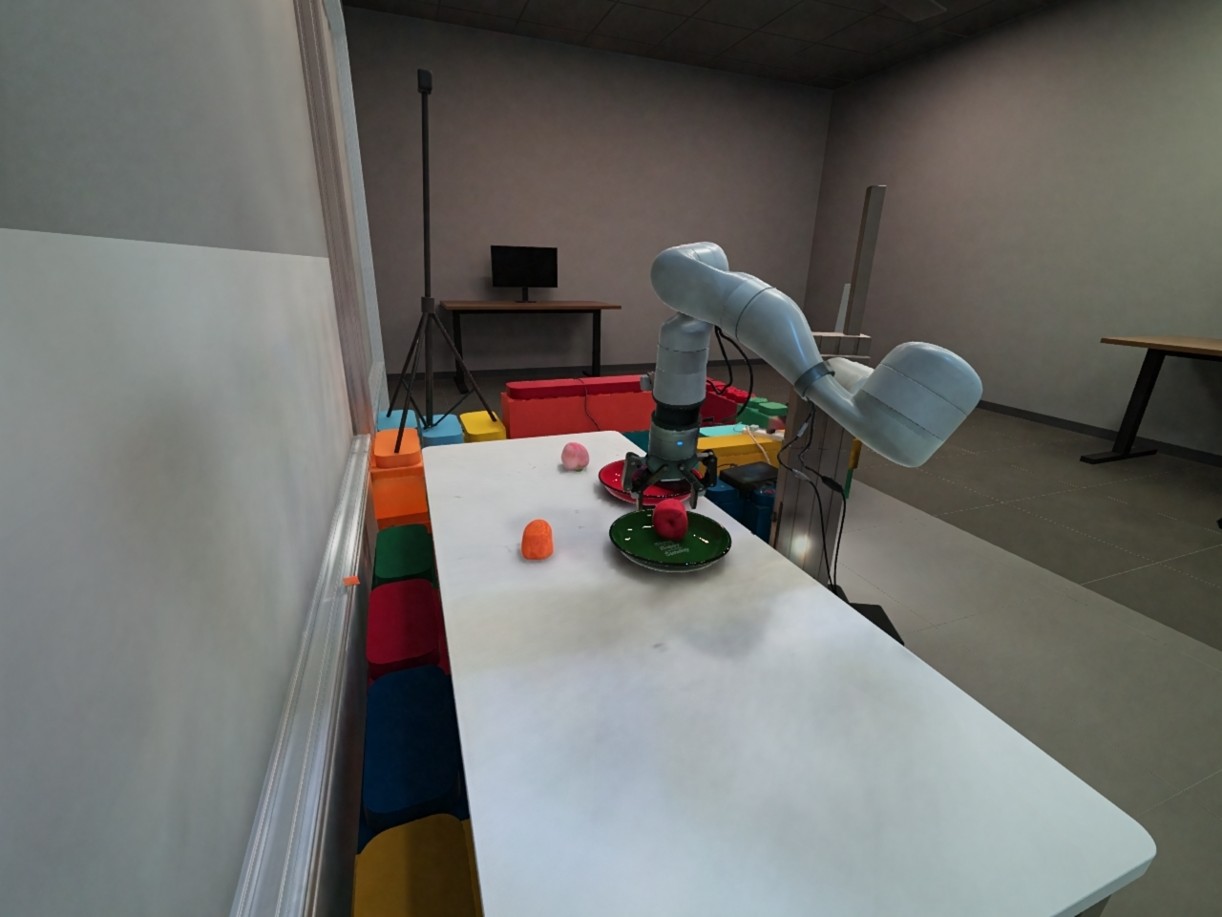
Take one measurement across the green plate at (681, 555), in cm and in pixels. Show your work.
Actual size ≈ 21.9 cm
Edge pixels: (609, 536), (731, 545)
Apparent size = √((731 - 609)² + (545 - 536)²) = 122 px
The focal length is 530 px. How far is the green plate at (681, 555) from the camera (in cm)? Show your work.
Distance from the camera = focal length × actual size / apparent size = 530 × 21.9 / 122 = 95.1 cm
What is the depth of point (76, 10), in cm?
36.0
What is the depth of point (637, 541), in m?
1.010
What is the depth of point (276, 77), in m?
1.052
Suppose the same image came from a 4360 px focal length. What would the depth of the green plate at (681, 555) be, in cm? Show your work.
Distance from the camera = focal length × actual size / apparent size = 4360 × 21.9 / 122 = 782.7 cm
